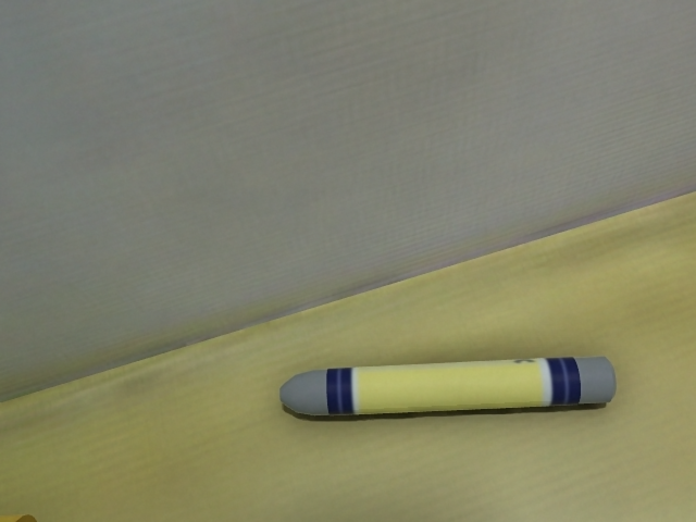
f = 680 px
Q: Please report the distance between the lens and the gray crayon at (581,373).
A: Around 14.4 cm.
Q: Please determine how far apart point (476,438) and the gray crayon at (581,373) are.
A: Around 2.7 cm.
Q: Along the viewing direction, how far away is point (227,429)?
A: Around 15.5 cm.
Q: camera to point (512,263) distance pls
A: Around 17.2 cm.
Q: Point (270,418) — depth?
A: Around 15.6 cm.
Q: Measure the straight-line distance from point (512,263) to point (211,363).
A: Around 7.9 cm.
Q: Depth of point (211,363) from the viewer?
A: Around 16.4 cm.
